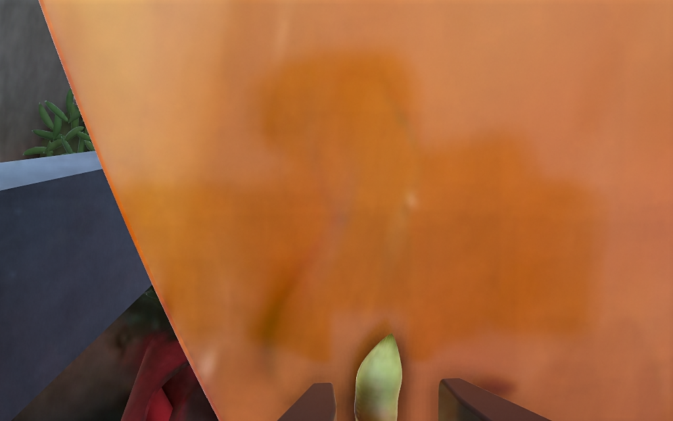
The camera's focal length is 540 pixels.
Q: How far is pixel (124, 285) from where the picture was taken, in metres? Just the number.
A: 0.520
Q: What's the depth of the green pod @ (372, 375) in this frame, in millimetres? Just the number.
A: 114
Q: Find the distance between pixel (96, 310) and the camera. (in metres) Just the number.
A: 0.456
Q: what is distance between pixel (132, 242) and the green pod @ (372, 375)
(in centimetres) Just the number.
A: 48.0
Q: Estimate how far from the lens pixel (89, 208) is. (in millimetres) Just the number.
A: 443
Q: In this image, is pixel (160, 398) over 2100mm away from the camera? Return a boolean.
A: false
